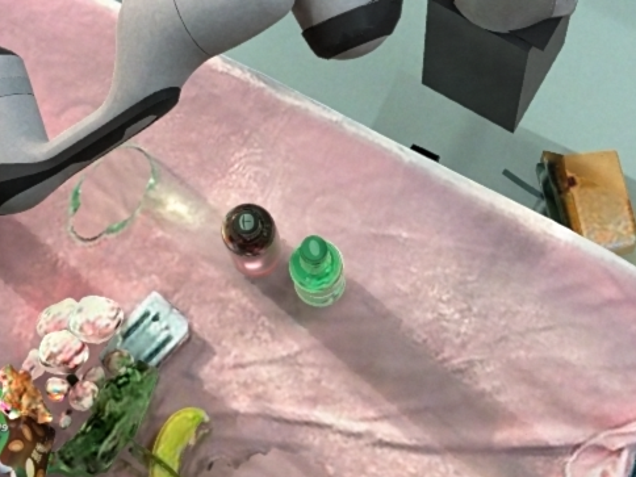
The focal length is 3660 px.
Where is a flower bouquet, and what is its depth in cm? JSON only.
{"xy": [120, 415], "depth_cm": 431.9}
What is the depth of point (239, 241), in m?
4.225
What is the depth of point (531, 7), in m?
4.369
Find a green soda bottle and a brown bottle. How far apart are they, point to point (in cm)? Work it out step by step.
Green soda bottle: pixel (313, 284), depth ≈ 423.5 cm
Brown bottle: pixel (256, 247), depth ≈ 423.2 cm
Difference in the image plane ≈ 7.8 cm
Depth difference = 423.5 - 423.2 = 0.3 cm
Distance = √(difference in the image plane² + depth difference²) = √(7.8² + 0.3²) = 7.8 cm
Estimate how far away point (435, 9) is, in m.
4.469
